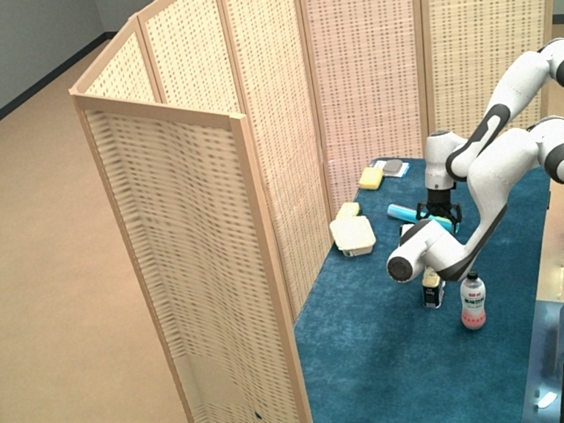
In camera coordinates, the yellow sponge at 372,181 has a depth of two hundred eighty-five centimetres.
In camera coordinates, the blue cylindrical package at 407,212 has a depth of two hundred sixty-two centimetres.
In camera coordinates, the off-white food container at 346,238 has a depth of two hundred fifty-four centimetres.
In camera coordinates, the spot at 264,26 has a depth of two hundred seventy-one centimetres.
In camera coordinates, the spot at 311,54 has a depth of three hundred three centimetres.
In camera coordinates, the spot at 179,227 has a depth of one hundred seventy-six centimetres.
